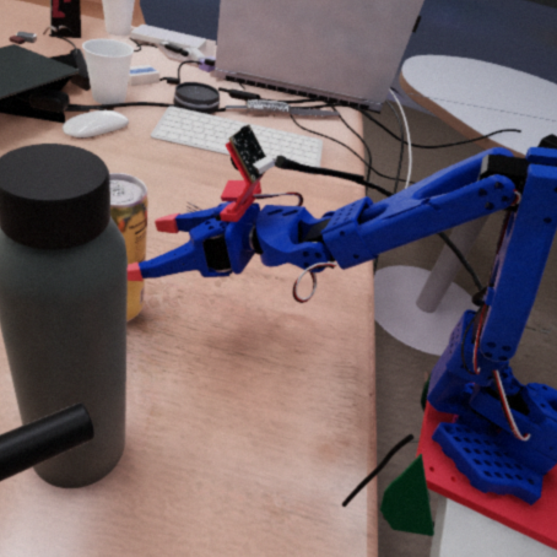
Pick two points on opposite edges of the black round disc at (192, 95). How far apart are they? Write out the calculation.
Real size: about 8.0 cm
Edges: (175, 92), (219, 101)
Apparent size = sqrt((219 - 175)^2 + (101 - 92)^2) = 45 px
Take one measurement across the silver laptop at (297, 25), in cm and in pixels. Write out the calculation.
Real size: about 34.9 cm
Edges: (219, 11), (405, 45)
Apparent size = sqrt((405 - 219)^2 + (45 - 11)^2) = 189 px
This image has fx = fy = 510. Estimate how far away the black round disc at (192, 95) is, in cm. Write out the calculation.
Distance from the camera = focal length * real size / apparent size = 510 * 8.0 / 45 = 90.7 cm
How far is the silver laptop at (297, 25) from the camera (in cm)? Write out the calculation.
Distance from the camera = focal length * real size / apparent size = 510 * 34.9 / 189 = 94.2 cm
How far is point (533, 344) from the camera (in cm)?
169.7
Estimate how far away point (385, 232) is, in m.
0.359
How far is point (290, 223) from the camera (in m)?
0.419
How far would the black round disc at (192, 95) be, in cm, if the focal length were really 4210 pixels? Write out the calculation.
Distance from the camera = focal length * real size / apparent size = 4210 * 8.0 / 45 = 748.4 cm
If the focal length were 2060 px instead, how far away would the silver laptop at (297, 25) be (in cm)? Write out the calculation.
Distance from the camera = focal length * real size / apparent size = 2060 * 34.9 / 189 = 380.4 cm
